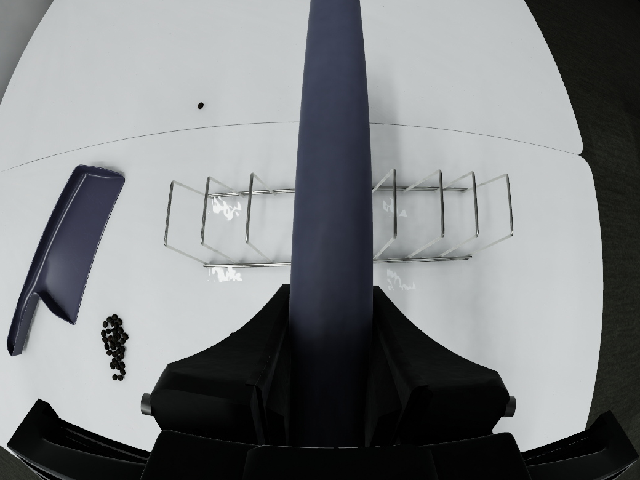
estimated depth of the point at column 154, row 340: 12.4 in
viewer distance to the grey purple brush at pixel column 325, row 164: 3.6 in
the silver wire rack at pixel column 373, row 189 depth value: 12.5 in
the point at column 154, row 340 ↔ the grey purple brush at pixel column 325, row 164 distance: 13.1 in
